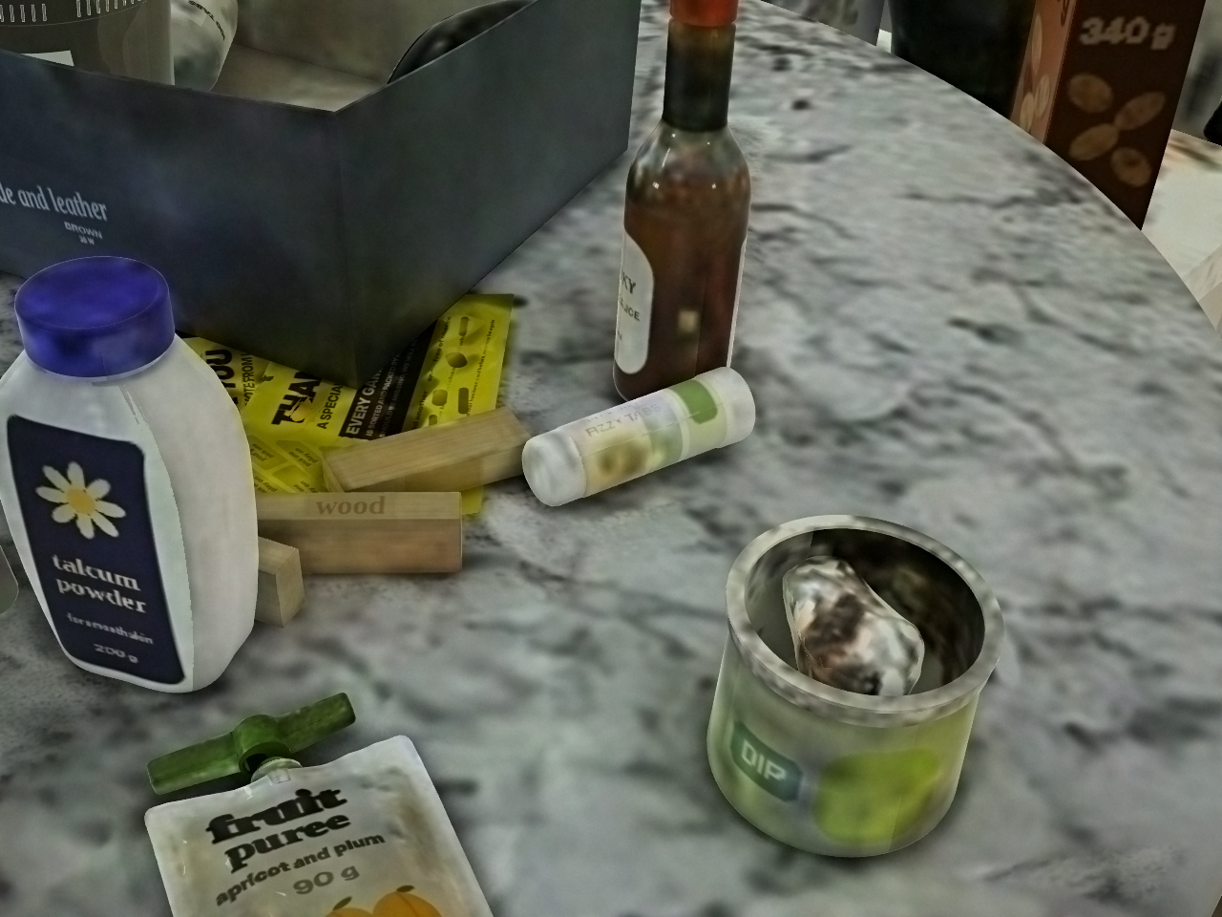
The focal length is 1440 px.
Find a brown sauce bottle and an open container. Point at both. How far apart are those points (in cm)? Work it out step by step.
Brown sauce bottle: pixel (697, 221), depth ≈ 53.2 cm
Open container: pixel (887, 686), depth ≈ 41.0 cm
Gap in the image plane ≈ 15.9 cm
Depth gap = 53.2 - 41.0 = 12.2 cm
Straight-line distance = sqrt(gap in the image plane^2 + depth gap^2) = sqrt(15.9^2 + 12.2^2) = 20.0 cm
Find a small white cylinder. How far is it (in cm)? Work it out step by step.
Location: (615, 451)
Edge pixels: (526, 478), (752, 395)
Apparent span = sqrt((752 - 526)^2 + (478 - 395)^2) = 241 px
Physical span ≈ 9.4 cm
Depth = focal length * physical span / apparent span = 1440 * 9.4 / 241 = 56.2 cm
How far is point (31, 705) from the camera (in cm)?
45.0
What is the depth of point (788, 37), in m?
0.929
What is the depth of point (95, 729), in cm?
44.4
